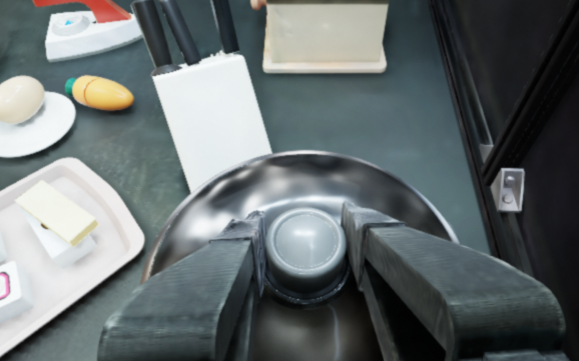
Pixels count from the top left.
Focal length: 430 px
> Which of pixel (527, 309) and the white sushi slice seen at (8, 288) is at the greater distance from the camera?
the white sushi slice seen at (8, 288)
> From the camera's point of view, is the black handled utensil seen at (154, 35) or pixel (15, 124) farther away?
pixel (15, 124)
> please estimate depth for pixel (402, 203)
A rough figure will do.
17 centimetres
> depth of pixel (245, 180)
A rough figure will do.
17 centimetres
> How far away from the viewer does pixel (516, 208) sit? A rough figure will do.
37 centimetres
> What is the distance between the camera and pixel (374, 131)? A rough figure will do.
46 centimetres
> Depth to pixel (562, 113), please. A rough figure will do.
31 centimetres
